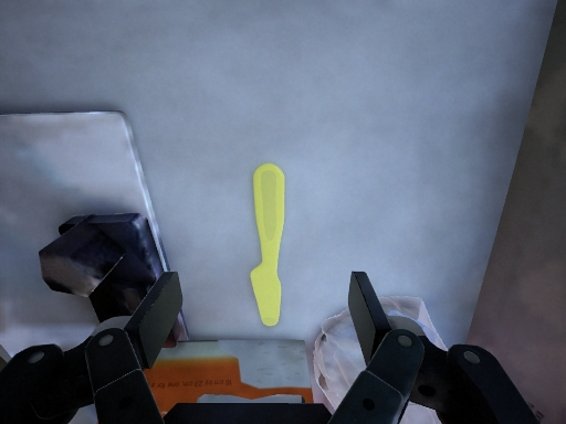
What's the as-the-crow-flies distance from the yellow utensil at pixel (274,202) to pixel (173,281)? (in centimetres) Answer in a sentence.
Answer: The segment joining the yellow utensil at pixel (274,202) and pixel (173,281) has a length of 9.6 cm.
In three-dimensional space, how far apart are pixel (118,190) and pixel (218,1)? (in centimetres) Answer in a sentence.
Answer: In the real scene, pixel (118,190) and pixel (218,1) are separated by 14.0 cm, point to point.
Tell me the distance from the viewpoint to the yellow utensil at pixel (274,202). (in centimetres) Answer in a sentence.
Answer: The distance from the camera to the yellow utensil at pixel (274,202) is 20.1 cm.
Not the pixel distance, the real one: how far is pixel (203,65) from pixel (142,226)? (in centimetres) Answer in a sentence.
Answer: The estimated distance from pixel (142,226) to pixel (203,65) is 12.1 cm.
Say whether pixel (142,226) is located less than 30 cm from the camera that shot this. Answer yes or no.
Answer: Yes.
